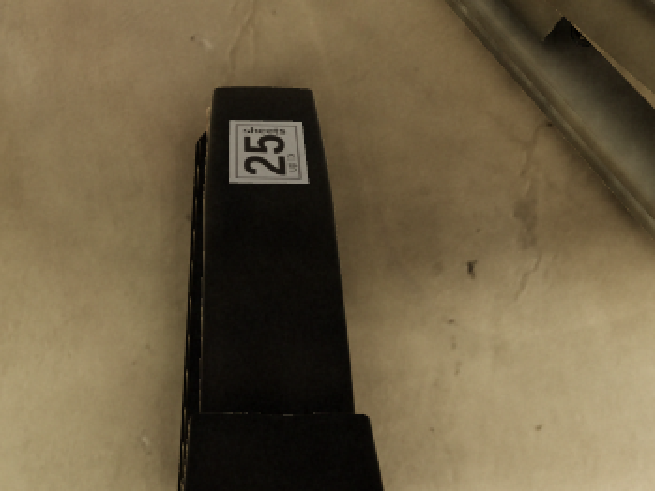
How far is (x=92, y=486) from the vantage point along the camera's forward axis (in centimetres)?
15.0

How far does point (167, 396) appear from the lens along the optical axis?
157 mm

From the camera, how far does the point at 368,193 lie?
178mm

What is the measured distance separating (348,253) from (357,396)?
0.04 m

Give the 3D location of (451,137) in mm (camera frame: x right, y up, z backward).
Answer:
(31, 29, -185)

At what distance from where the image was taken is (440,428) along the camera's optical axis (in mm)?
165

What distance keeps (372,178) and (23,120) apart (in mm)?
98

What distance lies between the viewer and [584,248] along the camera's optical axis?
18.1cm

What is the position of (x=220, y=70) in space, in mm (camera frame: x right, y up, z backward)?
(-33, 49, -181)

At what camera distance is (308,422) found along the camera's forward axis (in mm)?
88

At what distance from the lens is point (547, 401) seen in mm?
170

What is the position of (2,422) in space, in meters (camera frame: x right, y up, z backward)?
(-0.083, -0.045, -0.150)

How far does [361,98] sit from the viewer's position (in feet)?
0.60

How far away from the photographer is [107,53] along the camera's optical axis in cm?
17.8
